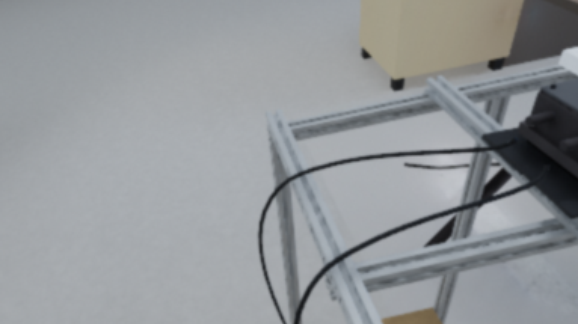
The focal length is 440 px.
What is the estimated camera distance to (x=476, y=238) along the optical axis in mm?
402

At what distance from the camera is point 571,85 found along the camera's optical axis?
423 millimetres

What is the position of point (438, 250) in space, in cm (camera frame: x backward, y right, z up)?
(-39.5, 12.9, -7.9)

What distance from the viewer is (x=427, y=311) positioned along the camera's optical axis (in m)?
0.927

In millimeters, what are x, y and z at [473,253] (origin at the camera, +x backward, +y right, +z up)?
(-389, 156, -80)

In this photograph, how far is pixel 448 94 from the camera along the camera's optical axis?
55.6 centimetres

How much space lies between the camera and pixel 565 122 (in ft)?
1.327

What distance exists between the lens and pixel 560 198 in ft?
1.309

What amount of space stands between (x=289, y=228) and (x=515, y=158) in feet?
1.078

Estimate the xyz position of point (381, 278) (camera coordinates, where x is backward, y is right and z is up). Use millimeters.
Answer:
(-377, 78, -99)

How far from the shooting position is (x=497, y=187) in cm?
111.4

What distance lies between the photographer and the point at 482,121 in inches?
20.36

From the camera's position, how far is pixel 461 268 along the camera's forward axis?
1.300ft
